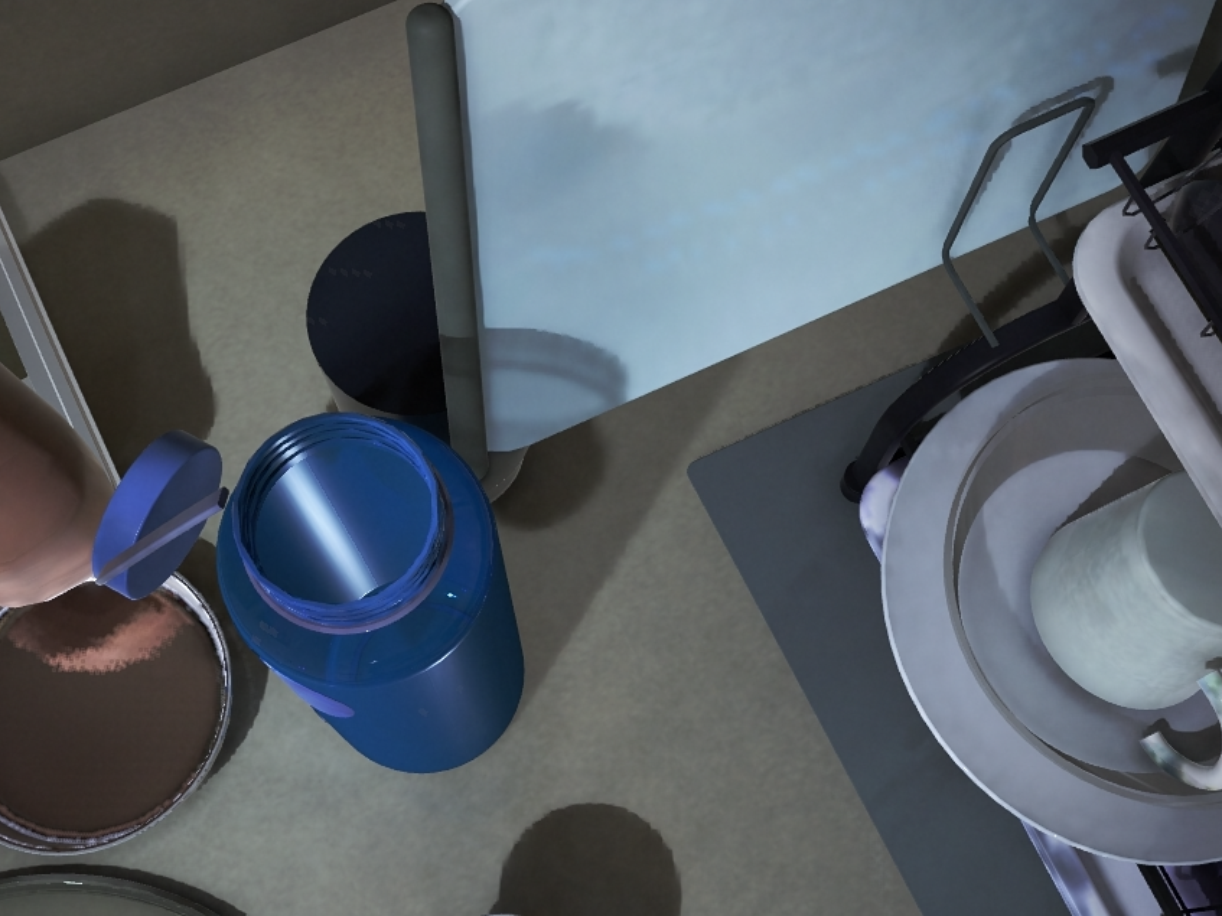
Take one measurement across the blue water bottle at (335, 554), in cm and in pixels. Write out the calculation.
True size ≈ 17.6 cm
Endpoints: (155, 439), (523, 675)
Size in pixels = √((523 − 155)² + (675 − 439)²) = 437 px
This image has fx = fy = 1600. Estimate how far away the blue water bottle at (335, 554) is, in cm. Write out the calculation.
Distance = focal length × true size ÷ size in pixels = 1600 × 17.6 ÷ 437 = 64.4 cm
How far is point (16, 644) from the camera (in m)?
0.75
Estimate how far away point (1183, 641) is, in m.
0.59
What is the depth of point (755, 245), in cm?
59.9
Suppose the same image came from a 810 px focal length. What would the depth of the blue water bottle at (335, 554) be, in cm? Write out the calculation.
Distance = focal length × true size ÷ size in pixels = 810 × 17.6 ÷ 437 = 32.6 cm
